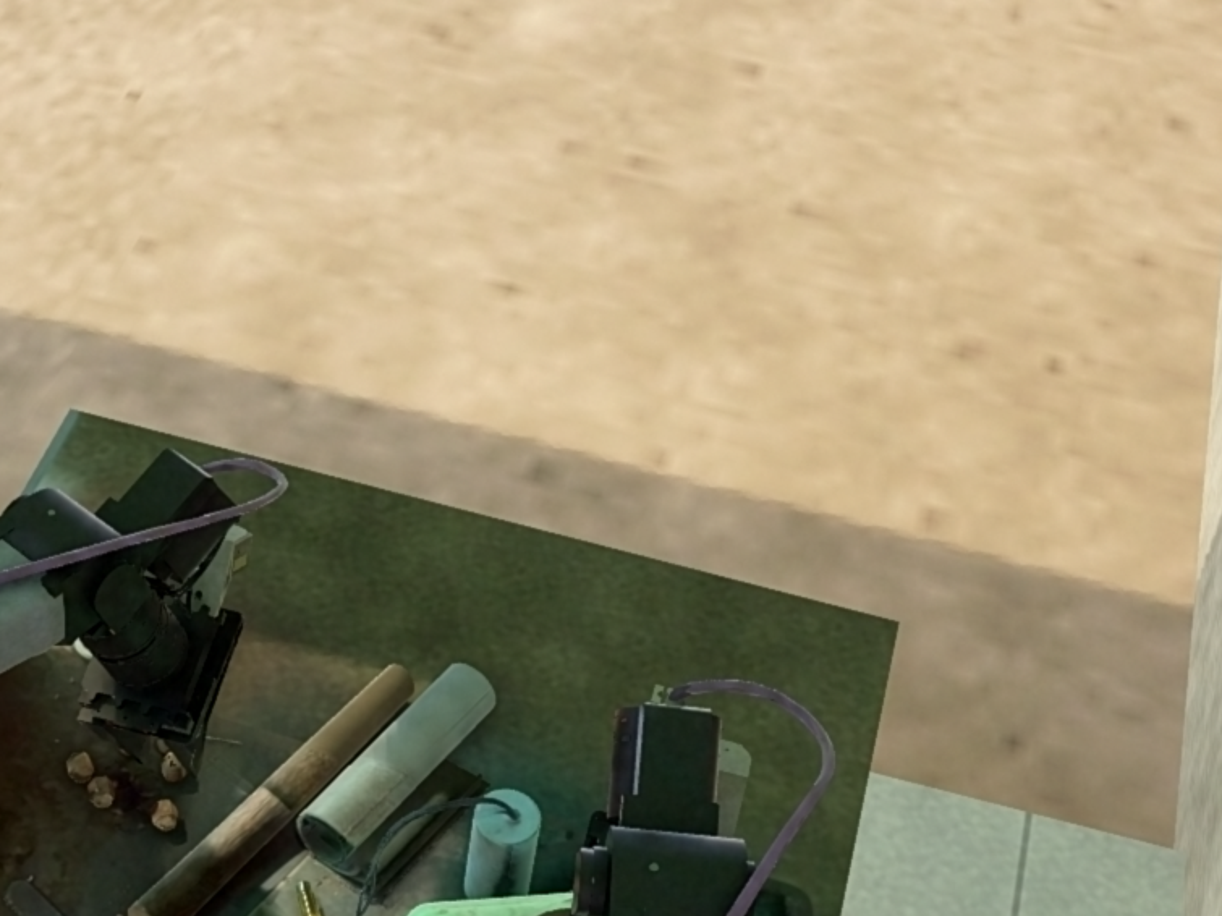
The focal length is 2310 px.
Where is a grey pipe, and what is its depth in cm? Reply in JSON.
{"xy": [416, 751], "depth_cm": 175.0}
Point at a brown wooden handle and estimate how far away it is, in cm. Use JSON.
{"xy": [335, 743], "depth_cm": 176.4}
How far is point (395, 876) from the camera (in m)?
1.725
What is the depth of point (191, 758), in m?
1.554
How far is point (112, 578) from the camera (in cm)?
137.7
